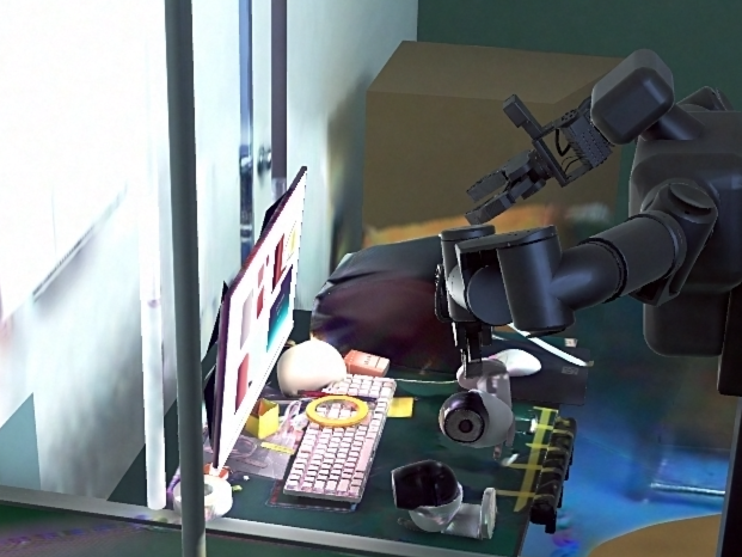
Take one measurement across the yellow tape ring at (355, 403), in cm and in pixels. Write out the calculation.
True size ~ 10.5 cm
Opposite edges: (306, 411), (368, 411)
Size in the image = 368 - 306 = 62 px
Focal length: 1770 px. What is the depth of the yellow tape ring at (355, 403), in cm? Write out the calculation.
Depth = focal length * true size / size in the image = 1770 * 10.5 / 62 = 299.8 cm
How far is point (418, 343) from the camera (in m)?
3.189
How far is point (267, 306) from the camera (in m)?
2.923
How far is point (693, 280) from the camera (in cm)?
251.0
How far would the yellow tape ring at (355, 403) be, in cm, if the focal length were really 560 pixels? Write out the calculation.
Depth = focal length * true size / size in the image = 560 * 10.5 / 62 = 94.8 cm
